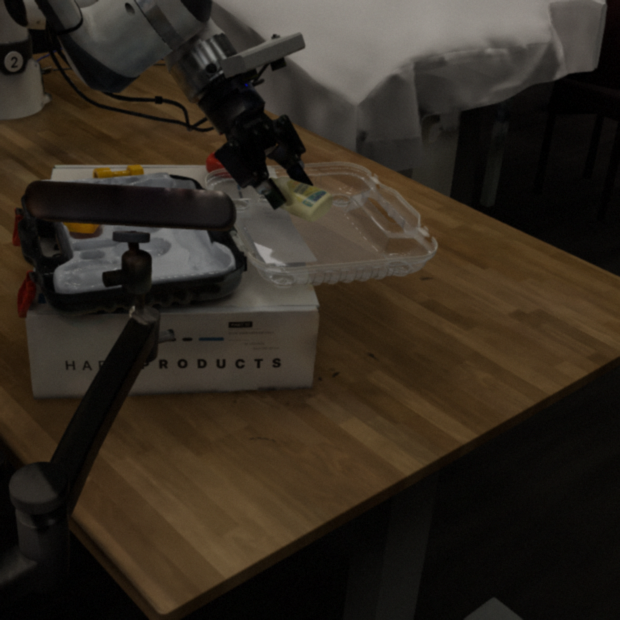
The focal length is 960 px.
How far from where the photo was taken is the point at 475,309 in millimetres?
1351

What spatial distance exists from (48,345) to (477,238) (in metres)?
0.747

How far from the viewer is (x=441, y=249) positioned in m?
1.501

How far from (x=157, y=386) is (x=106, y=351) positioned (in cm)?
7.6

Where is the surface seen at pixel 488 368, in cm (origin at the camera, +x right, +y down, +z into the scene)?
(22.8, 7.4, 122.6)

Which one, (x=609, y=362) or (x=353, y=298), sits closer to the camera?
(x=609, y=362)

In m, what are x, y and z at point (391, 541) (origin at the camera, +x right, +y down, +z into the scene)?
(0.108, 0.309, 1.288)

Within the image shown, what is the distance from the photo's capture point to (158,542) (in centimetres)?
93.0

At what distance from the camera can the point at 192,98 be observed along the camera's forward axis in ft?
4.053

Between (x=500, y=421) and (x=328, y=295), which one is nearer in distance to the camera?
(x=500, y=421)

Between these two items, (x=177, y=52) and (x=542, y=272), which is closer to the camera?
(x=177, y=52)

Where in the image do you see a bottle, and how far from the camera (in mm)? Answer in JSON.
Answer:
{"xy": [302, 194], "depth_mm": 1249}

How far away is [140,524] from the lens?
95.0cm

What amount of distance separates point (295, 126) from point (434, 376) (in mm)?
867

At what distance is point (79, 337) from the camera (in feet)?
3.516

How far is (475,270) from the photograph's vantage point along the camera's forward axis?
1.449 m

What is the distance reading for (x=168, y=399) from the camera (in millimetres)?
1127

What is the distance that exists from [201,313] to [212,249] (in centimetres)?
8.9
